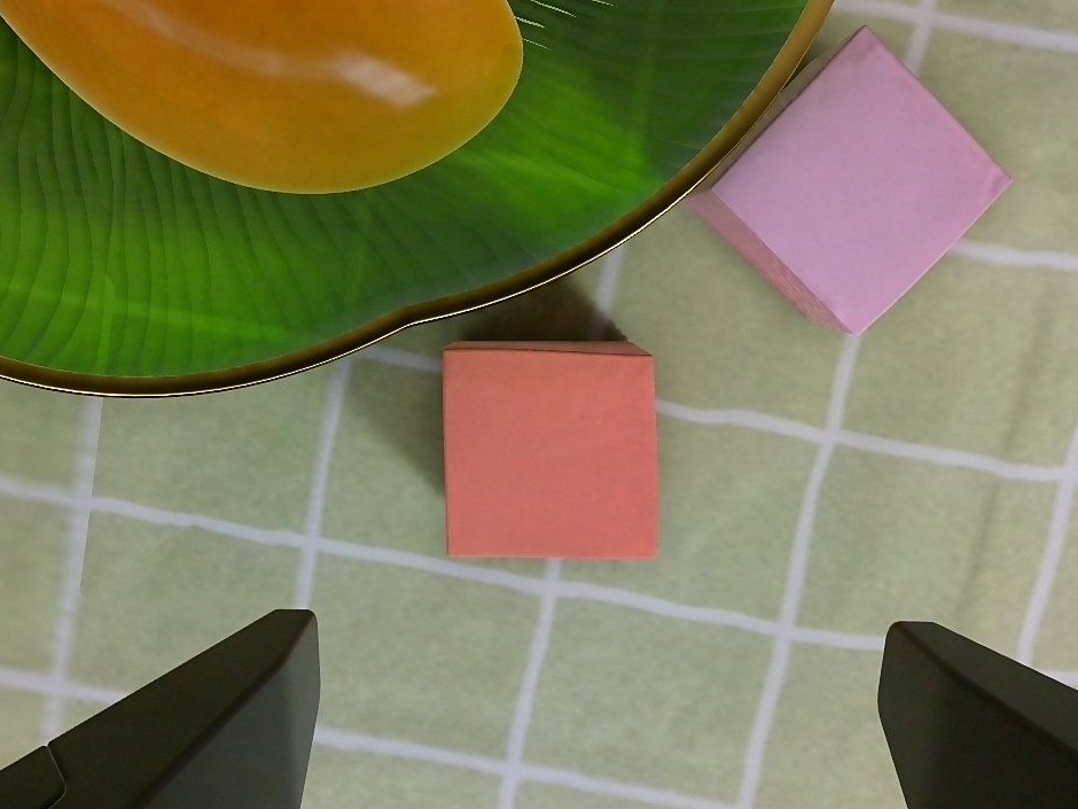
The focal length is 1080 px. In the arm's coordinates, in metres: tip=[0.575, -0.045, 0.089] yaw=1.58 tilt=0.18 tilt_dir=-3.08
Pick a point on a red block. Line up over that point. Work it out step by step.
Red block: pixel (532, 459)
Spot straight below the gripper: (570, 517)
Offset right in the picture ≈ -0.006 m
Offset up in the picture ≈ 0.009 m
Picture right, in the arm's axes = (cos(yaw), sin(yaw)) = (cos(1.58), sin(1.58)) = (-0.009, 1.000)
Picture up, in the arm's axes = (-sin(yaw), cos(yaw)) = (-1.000, -0.009)
Move = offset right × picture right + offset up × picture up = -0.006 × (-0.009, 1.000) + 0.009 × (-1.000, -0.009) = (-0.009, -0.006) m
Goal = tip + move = (0.575, -0.045) + (-0.009, -0.006) = (0.566, -0.051) m
Length of the move = √((-0.009)² + (-0.006)²) = 0.011 m
Already lined up (within 0.02 m)? 0.011 < 0.02, so yes
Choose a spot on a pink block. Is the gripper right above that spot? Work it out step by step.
Pink block: pixel (879, 217)
Spot straight below the gripper: (570, 517)
Offset right in the picture ≈ 0.046 m
Offset up in the picture ≈ 0.049 m
Picture right, in the arm's axes = (cos(yaw), sin(yaw)) = (cos(1.58), sin(1.58)) = (-0.009, 1.000)
Picture up, in the arm's axes = (-sin(yaw), cos(yaw)) = (-1.000, -0.009)
Move = offset right × picture right + offset up × picture up = 0.046 × (-0.009, 1.000) + 0.049 × (-1.000, -0.009) = (-0.049, 0.046) m
Goal = tip + move = (0.575, -0.045) + (-0.049, 0.046) = (0.526, 0.001) m
Length of the move = √((-0.049)² + 0.046²) = 0.067 m
Lined up (within 0.02 m)? 0.067 ≥ 0.02, so no
